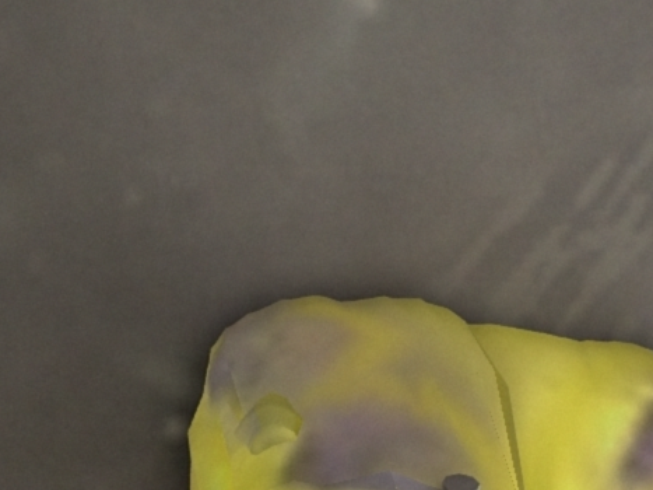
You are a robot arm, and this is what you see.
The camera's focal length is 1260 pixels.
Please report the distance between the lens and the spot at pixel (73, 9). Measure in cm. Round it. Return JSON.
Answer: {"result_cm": 11}
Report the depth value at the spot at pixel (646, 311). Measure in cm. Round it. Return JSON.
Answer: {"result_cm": 12}
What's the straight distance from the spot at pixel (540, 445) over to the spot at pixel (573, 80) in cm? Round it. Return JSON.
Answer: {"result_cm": 3}
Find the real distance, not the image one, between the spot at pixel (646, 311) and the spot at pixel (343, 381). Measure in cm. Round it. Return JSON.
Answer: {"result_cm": 3}
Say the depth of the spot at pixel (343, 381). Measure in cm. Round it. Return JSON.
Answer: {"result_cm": 10}
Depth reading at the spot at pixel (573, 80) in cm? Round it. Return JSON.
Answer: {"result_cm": 11}
